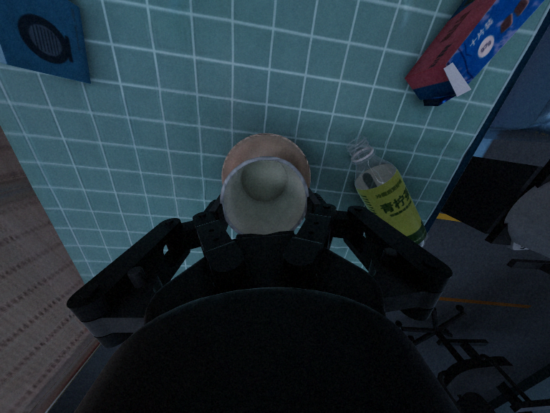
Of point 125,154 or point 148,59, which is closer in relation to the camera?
point 148,59

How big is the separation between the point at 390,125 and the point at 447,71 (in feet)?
0.26

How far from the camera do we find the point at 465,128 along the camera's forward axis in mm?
257

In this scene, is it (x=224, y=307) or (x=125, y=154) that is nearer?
(x=224, y=307)

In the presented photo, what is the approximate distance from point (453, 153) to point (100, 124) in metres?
0.53

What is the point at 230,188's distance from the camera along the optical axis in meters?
0.15

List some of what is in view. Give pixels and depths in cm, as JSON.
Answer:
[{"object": "white paper cup", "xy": [255, 181], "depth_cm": 20.3}, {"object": "long cookie box", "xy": [500, 17], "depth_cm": 16.3}]

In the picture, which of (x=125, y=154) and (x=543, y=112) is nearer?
(x=125, y=154)

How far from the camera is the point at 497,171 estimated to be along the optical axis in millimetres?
343

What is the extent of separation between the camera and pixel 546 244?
0.29 m

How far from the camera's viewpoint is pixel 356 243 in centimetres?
10.7

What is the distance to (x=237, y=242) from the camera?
84 mm

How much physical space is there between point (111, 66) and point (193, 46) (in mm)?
106

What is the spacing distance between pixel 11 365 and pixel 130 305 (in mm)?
765

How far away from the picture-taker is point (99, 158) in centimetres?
25.5

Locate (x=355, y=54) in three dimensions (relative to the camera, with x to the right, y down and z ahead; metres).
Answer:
(0.102, -0.192, 0.215)

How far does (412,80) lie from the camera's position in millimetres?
221

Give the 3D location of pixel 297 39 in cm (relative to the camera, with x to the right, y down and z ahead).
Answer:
(2.8, -20.3, 20.7)
